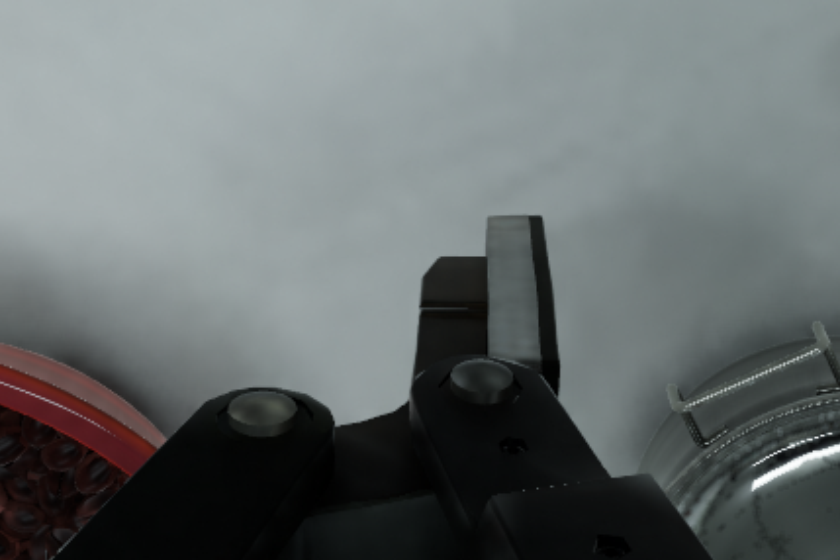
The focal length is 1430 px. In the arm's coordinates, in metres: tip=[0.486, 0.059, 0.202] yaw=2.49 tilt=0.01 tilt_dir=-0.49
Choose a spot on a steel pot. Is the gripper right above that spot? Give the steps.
Steel pot: pixel (772, 382)
Going straight down, the gripper lands at: (607, 8)
Gap right in the picture ≈ 0.035 m
Gap up in the picture ≈ -0.073 m
Picture right, in the arm's axes = (cos(yaw), sin(yaw)) = (cos(2.49), sin(2.49)) = (-0.795, 0.606)
Picture up, in the arm's axes = (-sin(yaw), cos(yaw)) = (-0.606, -0.795)
Move = gap right × picture right + gap up × picture up = 0.035 × (-0.795, 0.606) + (-0.073) × (-0.606, -0.795) = (0.016, 0.079) m
Goal = tip + move = (0.486, 0.059) + (0.016, 0.079) = (0.502, 0.138) m
Distance to move = √(0.016² + 0.079²) = 0.081 m
Lined up (within 0.02 m)? 0.081 ≥ 0.02, so no
